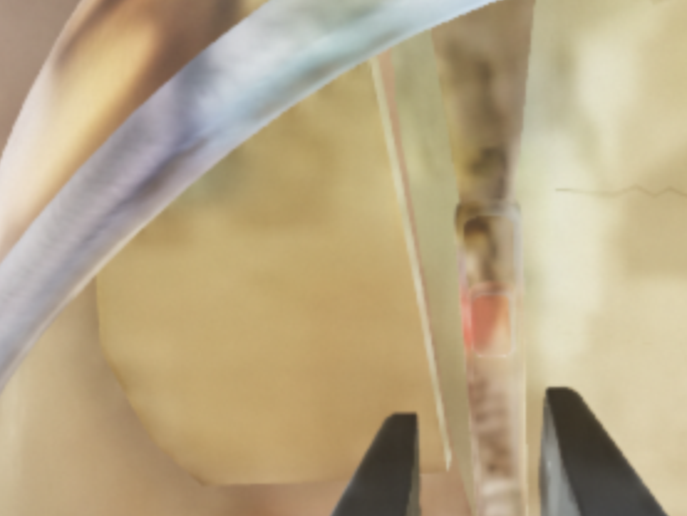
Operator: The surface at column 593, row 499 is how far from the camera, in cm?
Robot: 8 cm
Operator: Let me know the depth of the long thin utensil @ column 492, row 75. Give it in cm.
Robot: 11 cm
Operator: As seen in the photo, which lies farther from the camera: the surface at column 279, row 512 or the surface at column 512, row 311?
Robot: the surface at column 279, row 512
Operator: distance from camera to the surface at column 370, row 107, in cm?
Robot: 11 cm
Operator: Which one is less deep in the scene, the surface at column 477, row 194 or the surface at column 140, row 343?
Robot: the surface at column 477, row 194
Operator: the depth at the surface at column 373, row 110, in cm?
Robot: 11 cm
